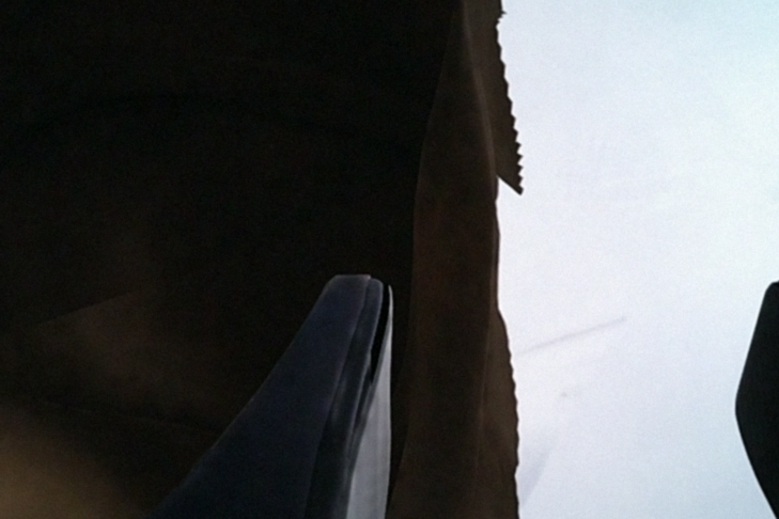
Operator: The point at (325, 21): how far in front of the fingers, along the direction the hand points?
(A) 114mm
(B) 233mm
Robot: B
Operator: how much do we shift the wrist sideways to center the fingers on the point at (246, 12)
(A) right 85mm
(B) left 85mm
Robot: B
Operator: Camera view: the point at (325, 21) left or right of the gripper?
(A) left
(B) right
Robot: A
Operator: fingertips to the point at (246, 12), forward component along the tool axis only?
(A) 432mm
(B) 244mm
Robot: B
